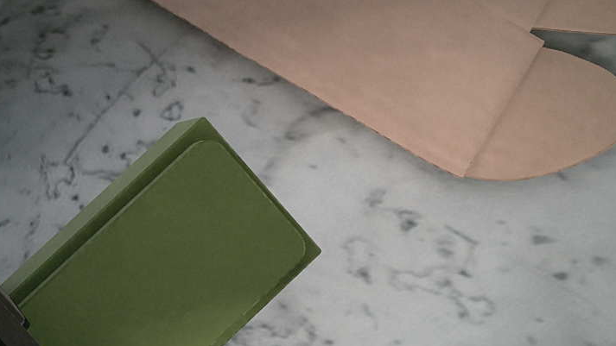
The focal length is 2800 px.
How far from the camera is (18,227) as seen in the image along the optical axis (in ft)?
2.12

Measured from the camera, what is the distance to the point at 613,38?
66.9cm

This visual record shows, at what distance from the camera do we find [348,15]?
2.161 feet

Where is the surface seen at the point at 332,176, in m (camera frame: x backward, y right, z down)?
(-0.656, 0.006, 0.001)

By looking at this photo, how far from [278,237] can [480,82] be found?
0.18m

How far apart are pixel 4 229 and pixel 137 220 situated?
17.6cm

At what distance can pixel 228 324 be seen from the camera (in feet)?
1.57

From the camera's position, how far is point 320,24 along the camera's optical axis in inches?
25.88

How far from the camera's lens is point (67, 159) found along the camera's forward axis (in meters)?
0.65

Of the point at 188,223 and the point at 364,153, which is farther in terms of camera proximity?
the point at 364,153

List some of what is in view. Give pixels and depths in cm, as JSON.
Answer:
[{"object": "small green block", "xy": [150, 319], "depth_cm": 47.5}]

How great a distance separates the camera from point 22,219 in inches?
25.48

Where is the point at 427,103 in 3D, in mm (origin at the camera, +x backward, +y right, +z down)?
(-654, 28, -16)

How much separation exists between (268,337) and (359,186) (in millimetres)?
42

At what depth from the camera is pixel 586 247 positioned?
25.83 inches

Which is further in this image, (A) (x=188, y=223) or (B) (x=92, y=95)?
(B) (x=92, y=95)

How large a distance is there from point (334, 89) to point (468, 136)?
0.109 ft
